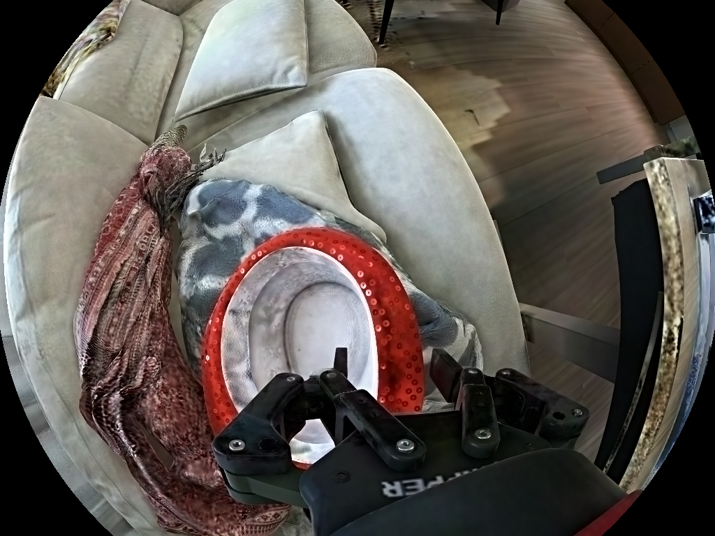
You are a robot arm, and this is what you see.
1. Is the spot at (x=140, y=248) positioned less than 820 millimetres from the arm's fingertips? Return a boolean.
true
2. Is the spot at (x=518, y=358) positioned less than 200 millimetres from the arm's fingertips? Return a boolean.
false
3. Is the spot at (x=228, y=264) positioned less than 300 millimetres from the arm's fingertips? Return a boolean.
true
